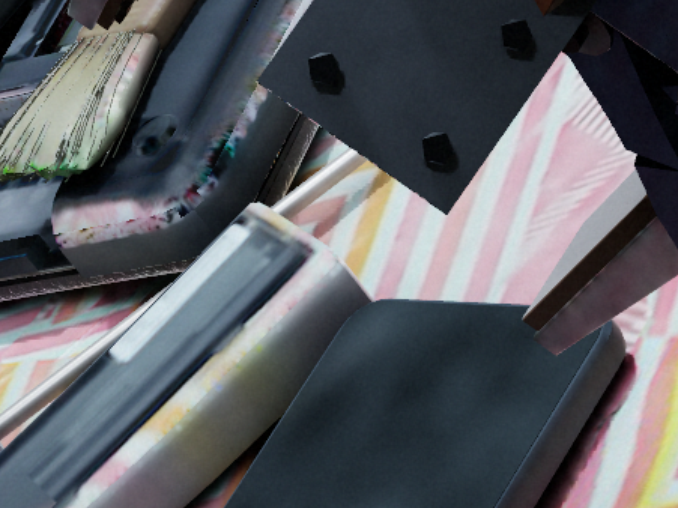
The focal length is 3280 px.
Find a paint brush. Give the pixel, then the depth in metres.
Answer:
(39,146), 0.763 metres

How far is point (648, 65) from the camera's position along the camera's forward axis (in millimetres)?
410

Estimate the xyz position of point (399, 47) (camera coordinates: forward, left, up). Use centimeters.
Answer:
(38.0, -0.7, 2.4)

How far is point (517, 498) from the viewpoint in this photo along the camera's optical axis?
2.063 feet

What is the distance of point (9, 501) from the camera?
702 millimetres

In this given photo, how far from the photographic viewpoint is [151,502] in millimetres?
692

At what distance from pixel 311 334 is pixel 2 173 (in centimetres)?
10.8

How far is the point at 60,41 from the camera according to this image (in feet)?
2.72

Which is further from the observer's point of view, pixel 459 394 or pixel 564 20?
pixel 459 394

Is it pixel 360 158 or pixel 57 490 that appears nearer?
pixel 57 490

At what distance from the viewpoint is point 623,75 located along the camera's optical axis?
1.345ft

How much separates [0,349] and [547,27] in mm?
428

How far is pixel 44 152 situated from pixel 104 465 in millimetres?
99

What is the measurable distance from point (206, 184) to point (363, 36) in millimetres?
361

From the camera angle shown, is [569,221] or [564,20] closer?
[564,20]

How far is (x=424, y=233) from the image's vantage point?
0.73 metres

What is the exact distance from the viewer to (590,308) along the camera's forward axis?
473mm

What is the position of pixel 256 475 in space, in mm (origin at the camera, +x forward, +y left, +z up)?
(676, 17, -46)
